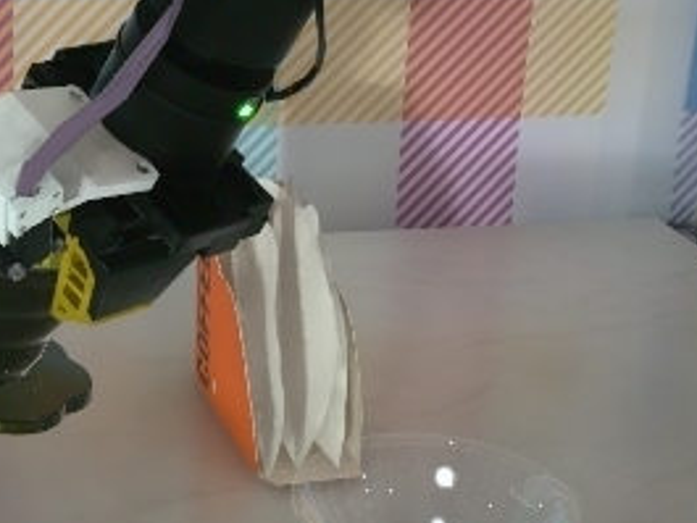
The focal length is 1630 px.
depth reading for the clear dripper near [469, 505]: 0.650 meters
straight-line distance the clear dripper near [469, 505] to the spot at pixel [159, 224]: 0.171 meters
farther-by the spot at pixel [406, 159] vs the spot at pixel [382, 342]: 0.171 meters
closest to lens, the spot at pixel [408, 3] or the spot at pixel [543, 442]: The spot at pixel [543, 442]
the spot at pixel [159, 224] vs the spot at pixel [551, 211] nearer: The spot at pixel [159, 224]
